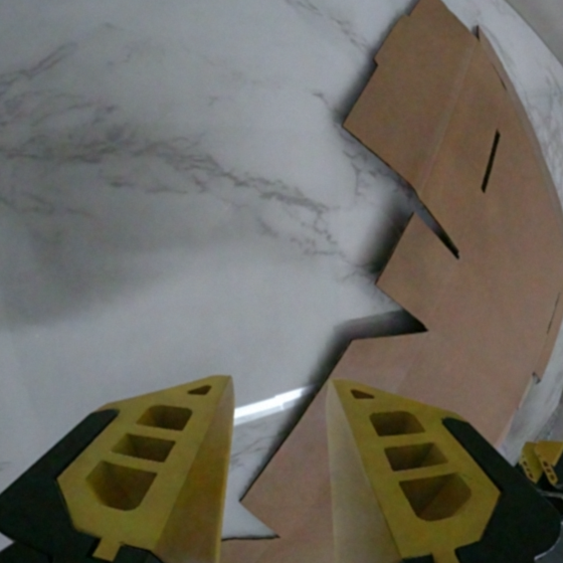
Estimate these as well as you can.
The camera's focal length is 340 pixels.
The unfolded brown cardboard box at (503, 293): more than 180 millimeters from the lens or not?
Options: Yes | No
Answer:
Yes
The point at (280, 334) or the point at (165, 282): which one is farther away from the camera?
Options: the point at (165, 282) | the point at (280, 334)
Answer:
the point at (280, 334)
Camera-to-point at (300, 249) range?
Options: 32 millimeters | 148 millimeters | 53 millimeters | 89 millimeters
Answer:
148 millimeters
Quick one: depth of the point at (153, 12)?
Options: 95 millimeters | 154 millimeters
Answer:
95 millimeters
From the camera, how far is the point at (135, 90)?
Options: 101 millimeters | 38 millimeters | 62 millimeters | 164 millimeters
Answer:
101 millimeters
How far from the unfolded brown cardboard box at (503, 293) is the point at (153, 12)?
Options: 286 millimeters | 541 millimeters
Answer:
286 millimeters
